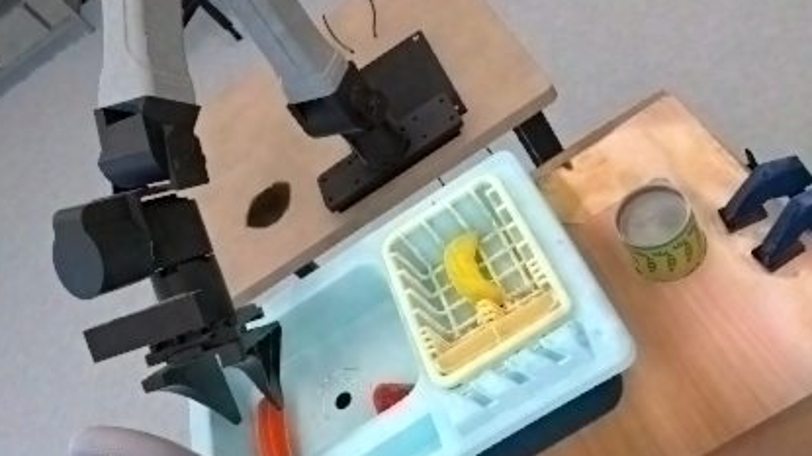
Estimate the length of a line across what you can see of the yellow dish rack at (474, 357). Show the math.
True size ≈ 13.0 cm
Edges: (407, 318), (538, 239)
Size in pixels = √((538 - 407)² + (318 - 239)²) = 153 px
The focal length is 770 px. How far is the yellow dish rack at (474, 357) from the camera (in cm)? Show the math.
Depth = focal length · true size / size in pixels = 770 · 13.0 / 153 = 65.4 cm
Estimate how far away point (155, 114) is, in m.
0.617
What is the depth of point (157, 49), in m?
0.632
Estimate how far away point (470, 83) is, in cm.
98.7
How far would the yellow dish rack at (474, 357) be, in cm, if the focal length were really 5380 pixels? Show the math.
Depth = focal length · true size / size in pixels = 5380 · 13.0 / 153 = 457.1 cm
